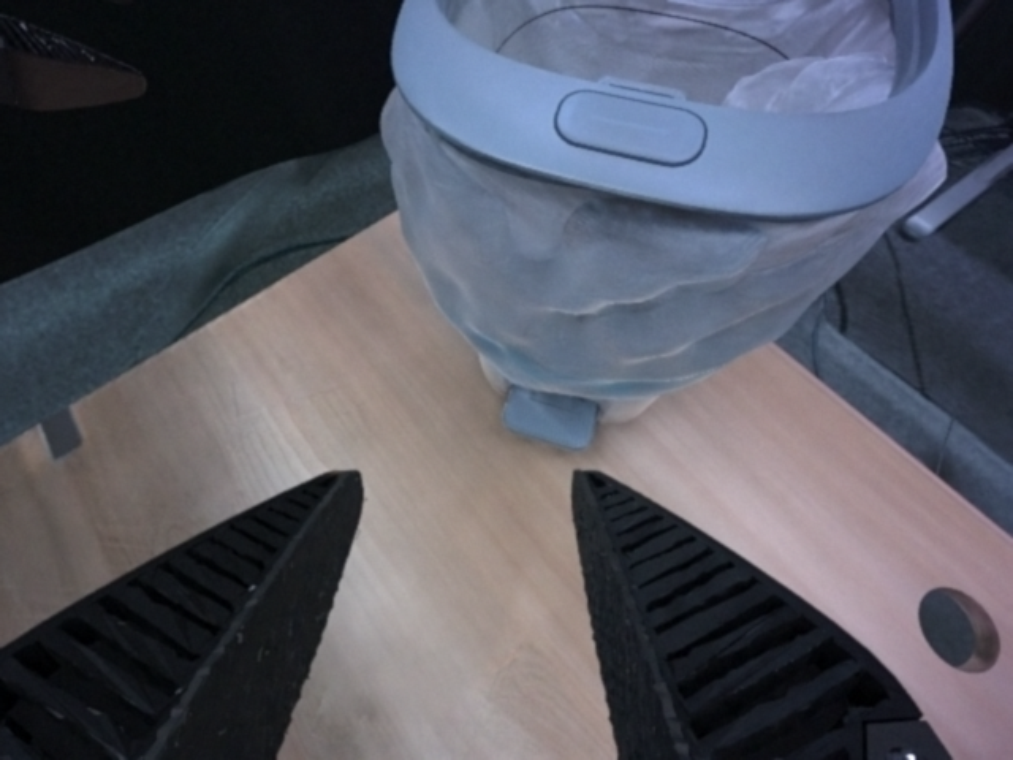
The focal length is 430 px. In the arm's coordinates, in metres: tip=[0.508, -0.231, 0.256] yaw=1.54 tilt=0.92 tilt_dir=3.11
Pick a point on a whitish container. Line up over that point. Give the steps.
Whitish container: pixel (600, 277)
Spot straight below the gripper: (497, 537)
Error right in the image ≈ 0.040 m
Error up in the image ≈ 0.071 m
Image right, in the arm's axes = (cos(yaw), sin(yaw)) = (cos(1.54), sin(1.54)) = (0.031, 1.000)
Image up, in the arm's axes = (-sin(yaw), cos(yaw)) = (-1.000, 0.031)
Move = error right × image right + error up × image up = 0.040 × (0.031, 1.000) + 0.071 × (-1.000, 0.031) = (-0.070, 0.042) m
Target = tip + move = (0.508, -0.231) + (-0.070, 0.042) = (0.438, -0.189) m
Length of the move = √((-0.070)² + 0.042²) = 0.082 m
Already lined up (within 0.02 m)? 0.082 ≥ 0.02, so no
